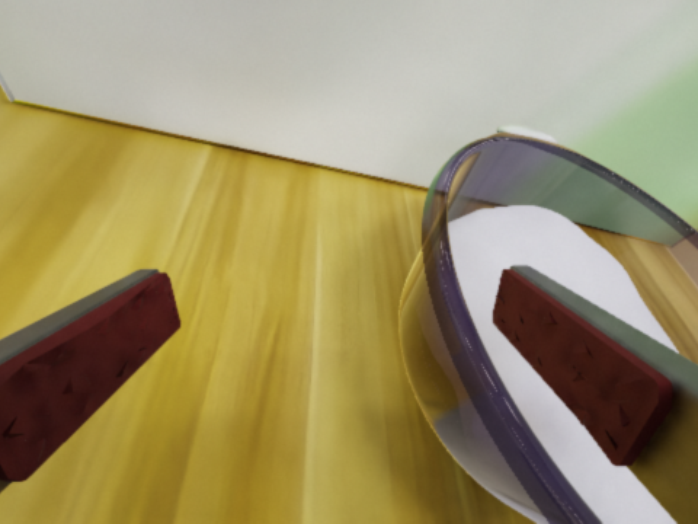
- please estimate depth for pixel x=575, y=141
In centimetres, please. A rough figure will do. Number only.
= 39
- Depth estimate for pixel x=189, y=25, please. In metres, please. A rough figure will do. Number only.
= 0.27
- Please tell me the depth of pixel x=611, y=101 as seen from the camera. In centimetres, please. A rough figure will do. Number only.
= 35
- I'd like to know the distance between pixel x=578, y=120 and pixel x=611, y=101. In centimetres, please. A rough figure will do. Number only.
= 4
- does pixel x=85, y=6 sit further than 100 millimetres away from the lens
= Yes.
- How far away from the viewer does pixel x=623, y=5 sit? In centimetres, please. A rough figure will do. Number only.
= 28
